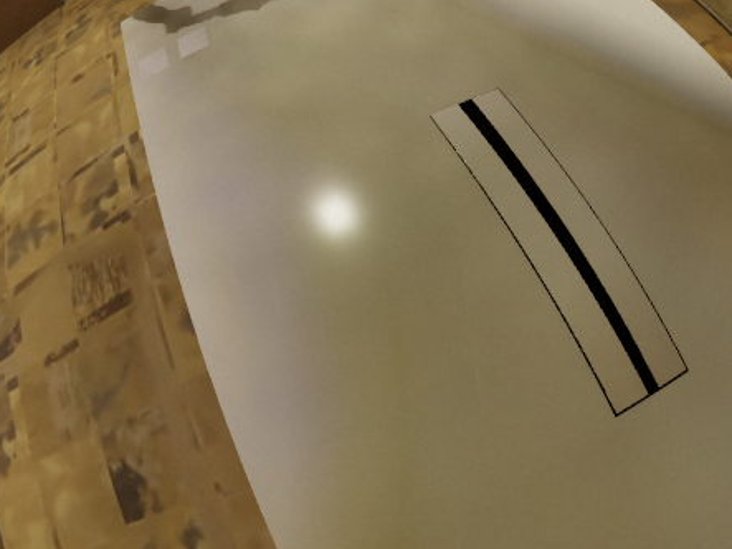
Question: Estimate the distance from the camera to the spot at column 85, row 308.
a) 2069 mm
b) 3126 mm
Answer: a

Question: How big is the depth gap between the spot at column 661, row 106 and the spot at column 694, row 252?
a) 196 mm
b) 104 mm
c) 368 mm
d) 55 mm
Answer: b

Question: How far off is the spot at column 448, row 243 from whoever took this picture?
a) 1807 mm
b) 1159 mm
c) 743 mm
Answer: c

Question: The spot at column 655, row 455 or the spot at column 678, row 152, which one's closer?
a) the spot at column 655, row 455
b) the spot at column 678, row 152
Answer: a

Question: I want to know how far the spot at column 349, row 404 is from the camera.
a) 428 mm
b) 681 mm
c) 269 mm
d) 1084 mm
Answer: b

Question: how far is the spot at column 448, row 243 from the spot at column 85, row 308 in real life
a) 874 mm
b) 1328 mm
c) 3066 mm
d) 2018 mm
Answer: d

